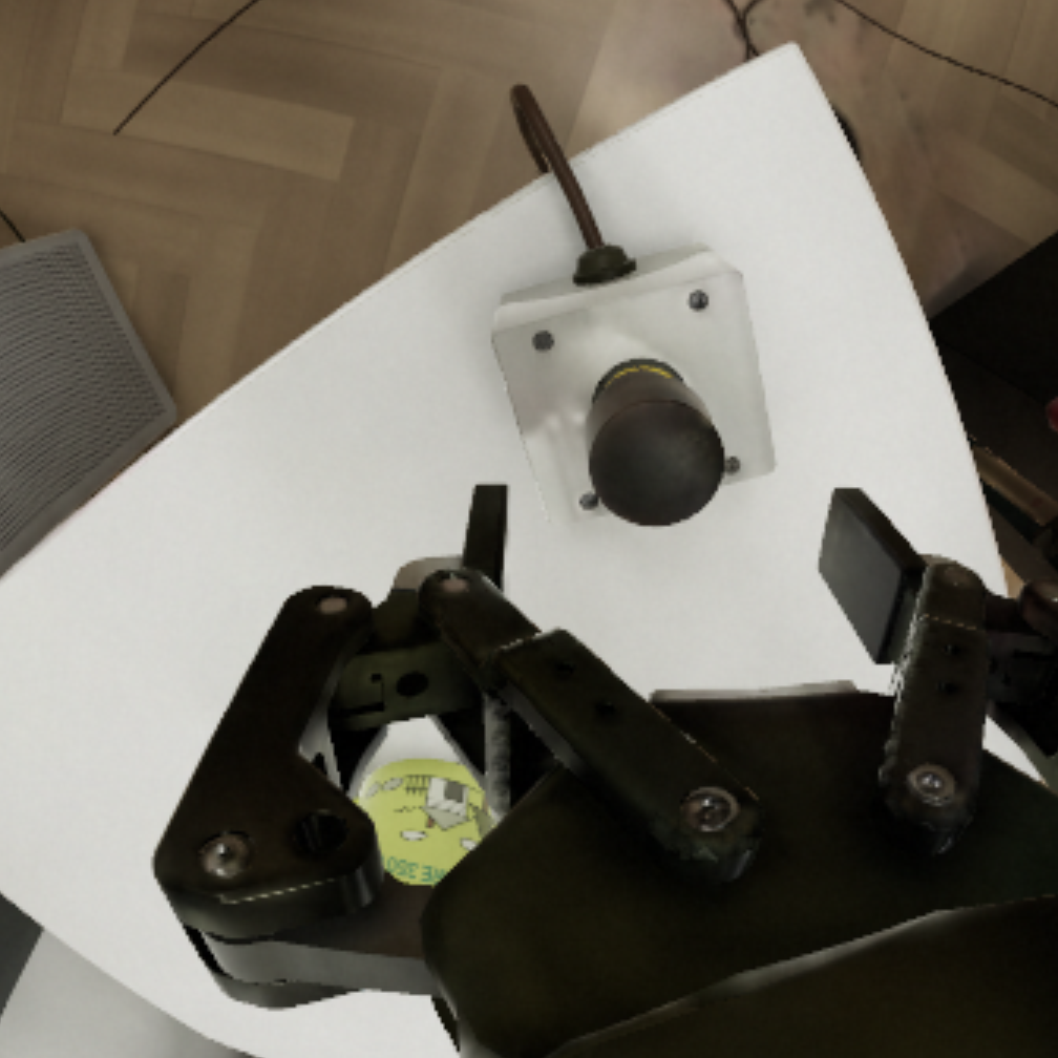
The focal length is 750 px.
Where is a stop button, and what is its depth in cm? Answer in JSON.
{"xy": [625, 392], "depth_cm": 19.7}
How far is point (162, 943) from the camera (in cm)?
50.4
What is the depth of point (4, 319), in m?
0.750
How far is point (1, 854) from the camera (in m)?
0.473
